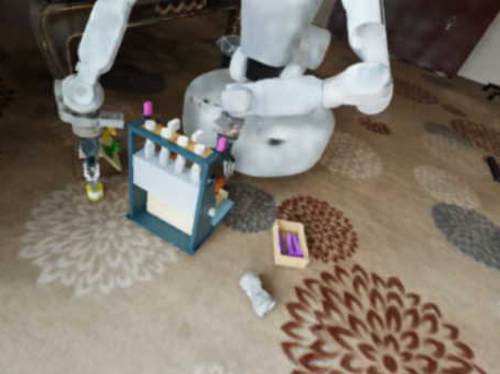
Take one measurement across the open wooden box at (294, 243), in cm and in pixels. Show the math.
Real span ≈ 10.8 cm
Endpoints: (274, 243), (306, 243)
Span in the image = 306 − 274 = 32 px
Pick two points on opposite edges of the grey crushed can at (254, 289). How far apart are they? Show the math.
Real span ≈ 11.2 cm
Endpoints: (244, 274), (268, 311)
Span in the image = √((268 − 244)² + (311 − 274)²) = 44 px
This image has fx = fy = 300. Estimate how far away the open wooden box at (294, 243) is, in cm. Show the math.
Distance from the camera = focal length × real span / span in the image = 300 × 10.8 / 32 = 101.2 cm
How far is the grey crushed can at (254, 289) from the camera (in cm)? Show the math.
Distance from the camera = focal length × real span / span in the image = 300 × 11.2 / 44 = 76.4 cm
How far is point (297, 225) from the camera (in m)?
1.03
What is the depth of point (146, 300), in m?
0.76
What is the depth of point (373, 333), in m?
0.83
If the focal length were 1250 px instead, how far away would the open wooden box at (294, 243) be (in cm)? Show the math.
Distance from the camera = focal length × real span / span in the image = 1250 × 10.8 / 32 = 421.9 cm
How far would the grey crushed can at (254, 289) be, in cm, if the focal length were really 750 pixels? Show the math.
Distance from the camera = focal length × real span / span in the image = 750 × 11.2 / 44 = 190.9 cm
